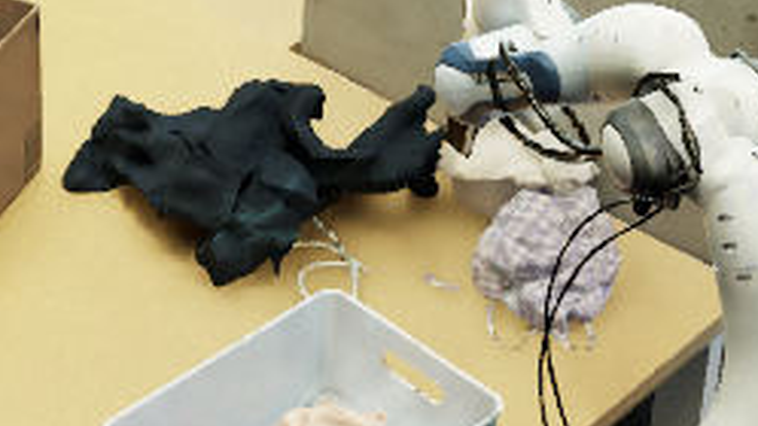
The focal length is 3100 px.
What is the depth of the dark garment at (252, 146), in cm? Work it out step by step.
True size ≈ 23.4 cm
Opposite edges: (245, 82), (266, 261)
Apparent size = √((266 - 245)² + (261 - 82)²) = 180 px
Depth = focal length · true size / apparent size = 3100 · 23.4 / 180 = 403.0 cm
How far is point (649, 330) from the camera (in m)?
3.877
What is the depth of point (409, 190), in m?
4.099
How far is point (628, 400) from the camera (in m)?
3.791
